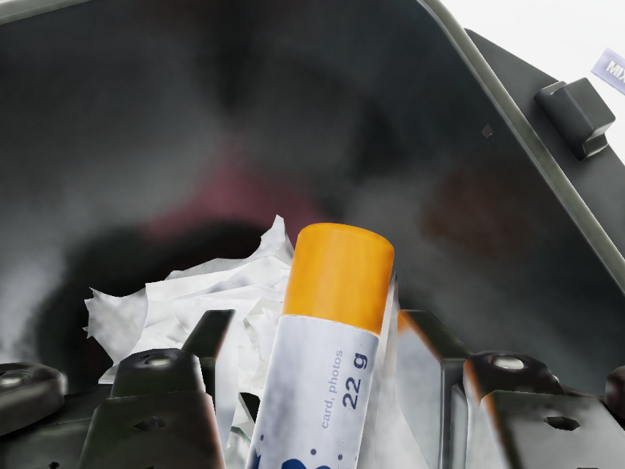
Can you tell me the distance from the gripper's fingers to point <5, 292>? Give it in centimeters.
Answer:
About 9.4 centimeters straight-line.
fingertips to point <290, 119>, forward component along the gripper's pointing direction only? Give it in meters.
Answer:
Approximately 0.048 meters.
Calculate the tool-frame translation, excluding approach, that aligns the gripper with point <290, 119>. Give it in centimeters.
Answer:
Shift 0.6 centimeters left and 5.7 centimeters up.
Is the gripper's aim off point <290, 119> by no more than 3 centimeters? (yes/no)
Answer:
no
